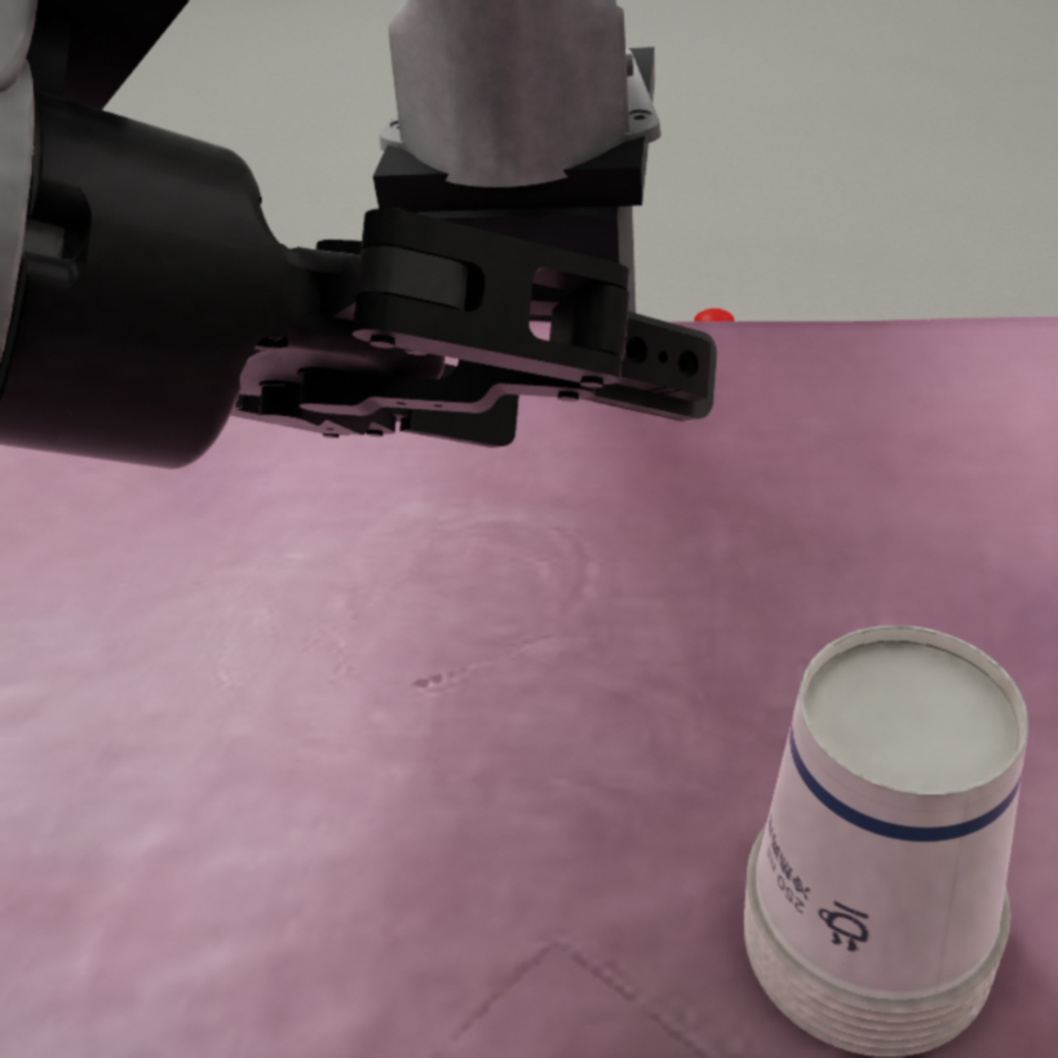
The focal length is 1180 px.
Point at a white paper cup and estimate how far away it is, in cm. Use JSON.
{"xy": [896, 861], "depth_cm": 28.5}
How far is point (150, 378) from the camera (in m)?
0.240
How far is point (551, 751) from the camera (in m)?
0.427
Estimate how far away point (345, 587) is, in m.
0.501
